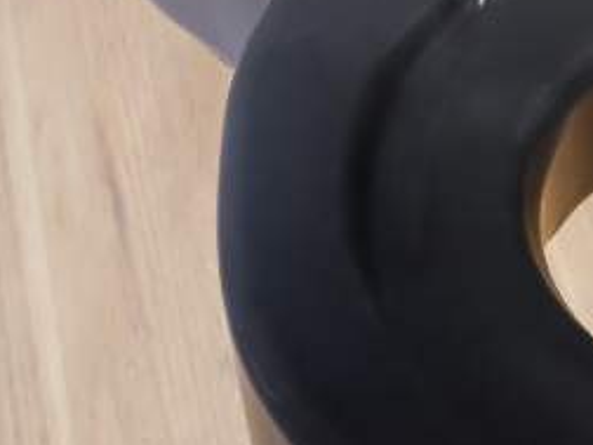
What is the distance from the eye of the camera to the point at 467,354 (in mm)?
76

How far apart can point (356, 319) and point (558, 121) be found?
2.0 cm

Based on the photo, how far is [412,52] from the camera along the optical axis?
0.091m

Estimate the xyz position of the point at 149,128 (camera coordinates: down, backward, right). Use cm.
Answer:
(-2.7, -44.0, -4.1)

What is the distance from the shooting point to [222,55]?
11.1 centimetres

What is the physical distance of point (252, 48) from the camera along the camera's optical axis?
91 millimetres

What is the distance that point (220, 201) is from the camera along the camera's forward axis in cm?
8.4

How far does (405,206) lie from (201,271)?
32.6 cm

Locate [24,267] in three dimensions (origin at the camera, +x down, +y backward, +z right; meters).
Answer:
(0.013, -0.478, -0.082)

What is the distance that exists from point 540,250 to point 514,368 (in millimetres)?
10

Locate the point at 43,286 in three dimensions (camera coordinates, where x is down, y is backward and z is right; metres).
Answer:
(0.019, -0.467, -0.075)

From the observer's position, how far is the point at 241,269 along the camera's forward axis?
8.0cm

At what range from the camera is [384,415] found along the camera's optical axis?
0.241 feet

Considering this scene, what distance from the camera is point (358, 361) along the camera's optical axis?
2.98 inches

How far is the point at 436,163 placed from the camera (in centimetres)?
8.5
